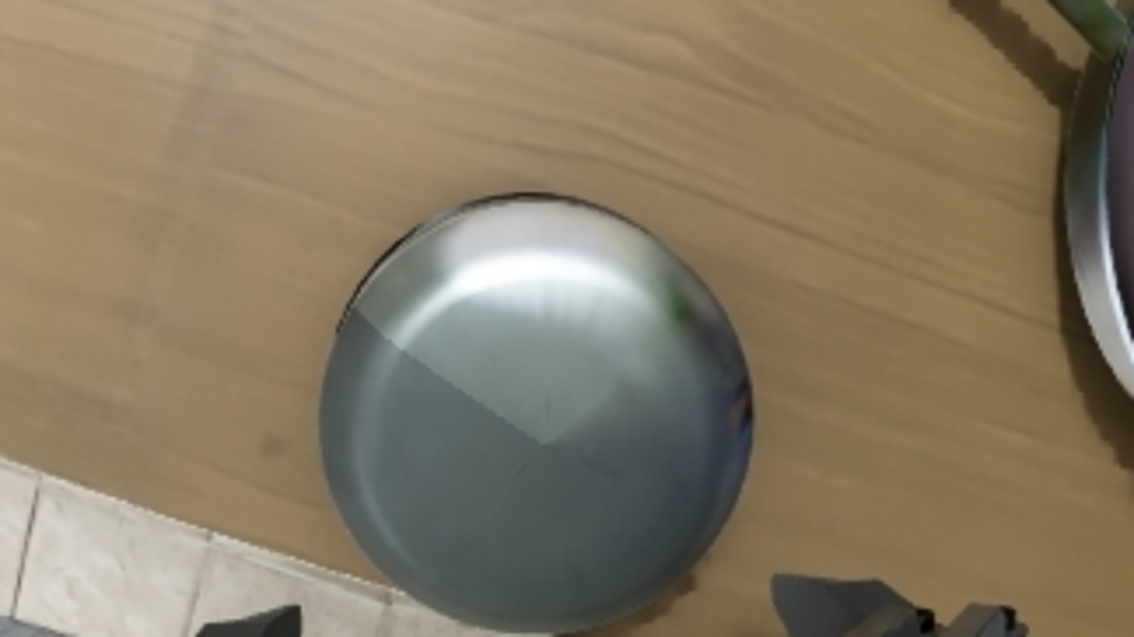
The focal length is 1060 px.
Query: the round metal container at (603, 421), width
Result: 11.2 centimeters
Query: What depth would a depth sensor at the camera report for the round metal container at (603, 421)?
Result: 25.8 centimeters
